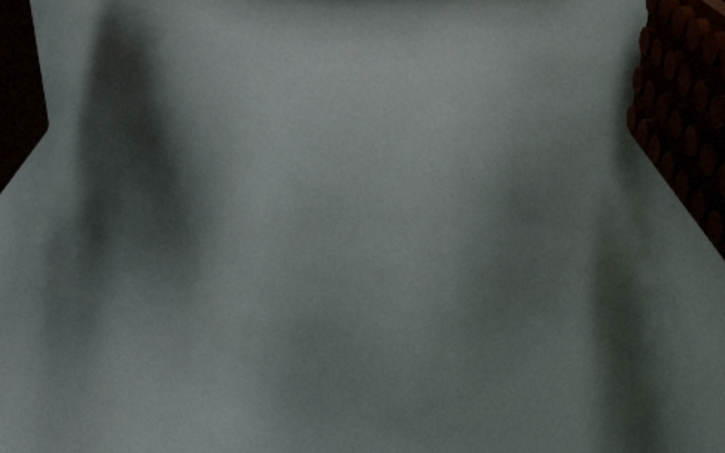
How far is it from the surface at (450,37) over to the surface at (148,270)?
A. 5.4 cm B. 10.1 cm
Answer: A
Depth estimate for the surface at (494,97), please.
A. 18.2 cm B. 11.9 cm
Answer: B
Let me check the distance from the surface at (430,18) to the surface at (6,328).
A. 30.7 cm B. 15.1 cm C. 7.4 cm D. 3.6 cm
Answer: C
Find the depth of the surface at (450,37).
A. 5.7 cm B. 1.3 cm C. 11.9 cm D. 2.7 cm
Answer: C
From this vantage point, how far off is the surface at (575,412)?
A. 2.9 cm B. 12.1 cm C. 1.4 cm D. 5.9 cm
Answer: B
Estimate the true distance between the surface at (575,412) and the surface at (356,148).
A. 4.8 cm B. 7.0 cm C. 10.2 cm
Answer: A
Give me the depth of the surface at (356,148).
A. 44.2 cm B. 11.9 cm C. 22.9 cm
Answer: B
